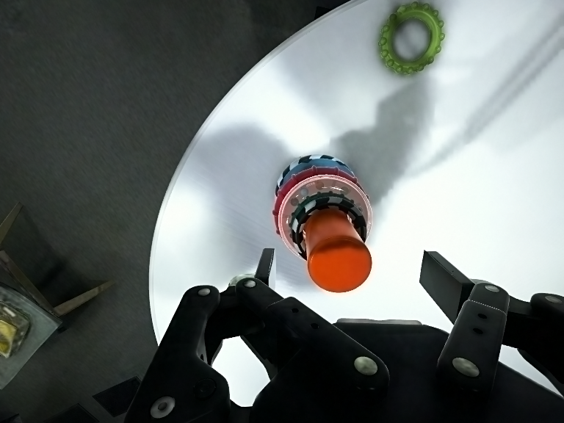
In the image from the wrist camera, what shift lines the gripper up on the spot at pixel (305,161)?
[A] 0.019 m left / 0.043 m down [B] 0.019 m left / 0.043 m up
B
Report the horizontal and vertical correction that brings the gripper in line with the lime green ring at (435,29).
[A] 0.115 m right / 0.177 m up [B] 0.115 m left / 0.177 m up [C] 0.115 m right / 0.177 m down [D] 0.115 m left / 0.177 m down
A
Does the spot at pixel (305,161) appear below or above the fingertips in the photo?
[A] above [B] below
A
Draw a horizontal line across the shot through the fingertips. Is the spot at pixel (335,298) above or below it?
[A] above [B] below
B
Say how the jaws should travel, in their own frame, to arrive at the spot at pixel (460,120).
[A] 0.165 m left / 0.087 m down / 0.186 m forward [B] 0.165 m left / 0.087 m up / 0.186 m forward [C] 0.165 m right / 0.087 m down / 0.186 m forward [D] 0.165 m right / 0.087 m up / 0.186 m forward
D
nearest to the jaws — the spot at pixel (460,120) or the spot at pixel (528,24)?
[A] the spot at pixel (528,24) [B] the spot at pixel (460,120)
B
